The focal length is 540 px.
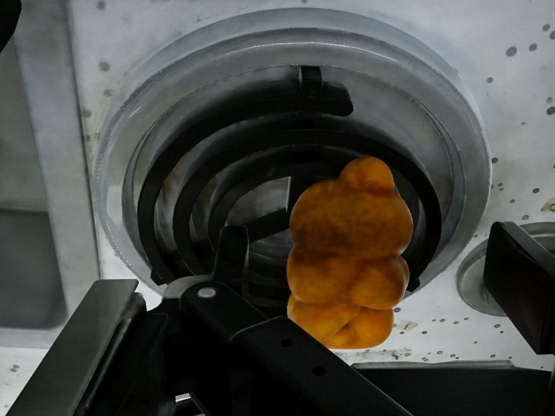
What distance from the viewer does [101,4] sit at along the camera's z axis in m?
0.145

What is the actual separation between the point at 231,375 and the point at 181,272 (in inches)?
3.91

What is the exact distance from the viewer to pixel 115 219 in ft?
0.591

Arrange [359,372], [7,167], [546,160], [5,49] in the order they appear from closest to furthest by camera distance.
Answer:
[359,372] < [546,160] < [5,49] < [7,167]

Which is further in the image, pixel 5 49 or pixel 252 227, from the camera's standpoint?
pixel 5 49

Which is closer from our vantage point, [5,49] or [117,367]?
[117,367]

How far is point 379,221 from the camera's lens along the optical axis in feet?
0.489

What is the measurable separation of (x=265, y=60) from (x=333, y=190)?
0.040m

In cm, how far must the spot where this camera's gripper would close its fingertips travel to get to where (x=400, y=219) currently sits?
2.0

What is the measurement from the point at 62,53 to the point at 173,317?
0.084 metres

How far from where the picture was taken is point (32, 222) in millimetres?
274

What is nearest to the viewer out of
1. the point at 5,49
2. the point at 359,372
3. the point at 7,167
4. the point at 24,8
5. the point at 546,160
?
the point at 359,372

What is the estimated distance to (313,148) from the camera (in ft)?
0.540

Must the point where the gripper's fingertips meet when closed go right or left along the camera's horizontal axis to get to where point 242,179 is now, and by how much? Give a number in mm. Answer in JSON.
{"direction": "left", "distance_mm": 38}

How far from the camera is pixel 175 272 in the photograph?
0.193m

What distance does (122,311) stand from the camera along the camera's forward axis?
0.103 m

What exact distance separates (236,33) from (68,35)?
0.047 meters

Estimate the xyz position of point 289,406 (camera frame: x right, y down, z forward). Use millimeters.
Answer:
(2, 31, 84)

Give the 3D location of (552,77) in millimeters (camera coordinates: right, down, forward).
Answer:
(84, -40, 163)

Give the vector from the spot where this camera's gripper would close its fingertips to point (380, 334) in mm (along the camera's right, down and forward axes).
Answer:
(7, 34, 10)

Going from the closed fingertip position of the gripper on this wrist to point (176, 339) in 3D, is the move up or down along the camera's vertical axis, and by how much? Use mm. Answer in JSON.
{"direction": "down", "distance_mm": 18}

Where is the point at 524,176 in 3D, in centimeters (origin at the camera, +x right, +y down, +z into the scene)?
(8.7, -1.1, 18.9)

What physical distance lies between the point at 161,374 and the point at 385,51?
99 millimetres

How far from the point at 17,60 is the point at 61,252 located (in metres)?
0.078

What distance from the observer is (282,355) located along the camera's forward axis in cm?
9.0

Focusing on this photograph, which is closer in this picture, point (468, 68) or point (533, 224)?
point (468, 68)

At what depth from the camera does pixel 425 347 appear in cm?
25.7
